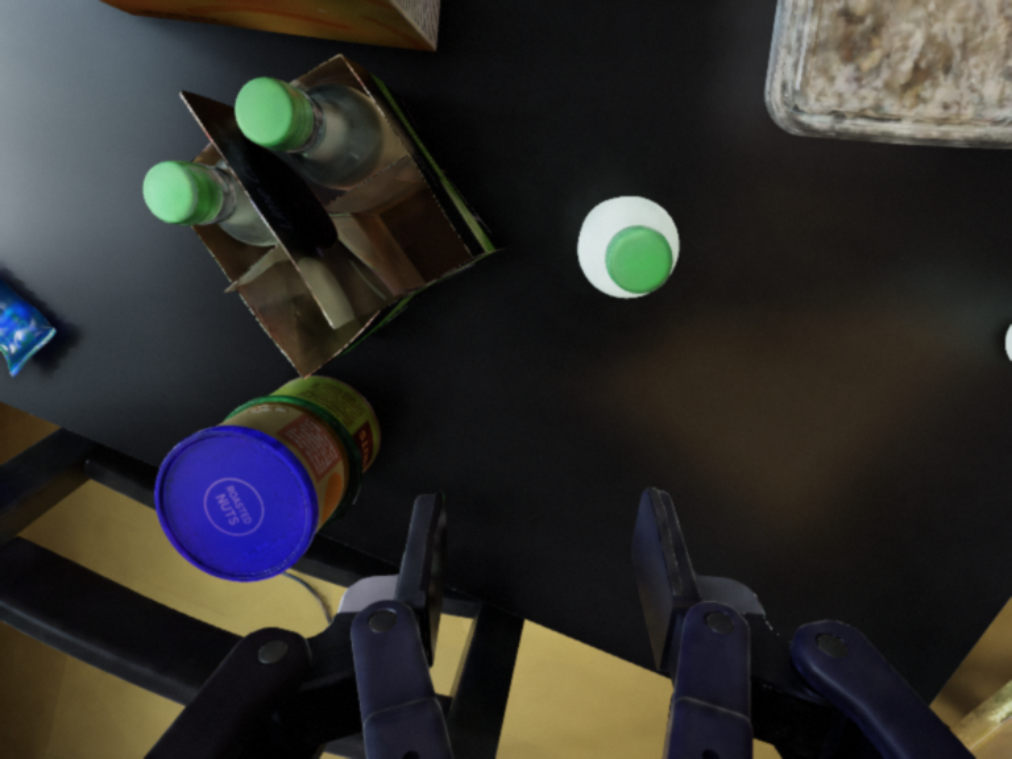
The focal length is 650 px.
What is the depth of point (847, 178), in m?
0.383
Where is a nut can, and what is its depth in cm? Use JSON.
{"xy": [254, 477], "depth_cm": 33.9}
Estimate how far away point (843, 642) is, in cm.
11.3
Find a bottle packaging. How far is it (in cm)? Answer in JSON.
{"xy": [368, 252], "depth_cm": 35.0}
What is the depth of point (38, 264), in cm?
45.6
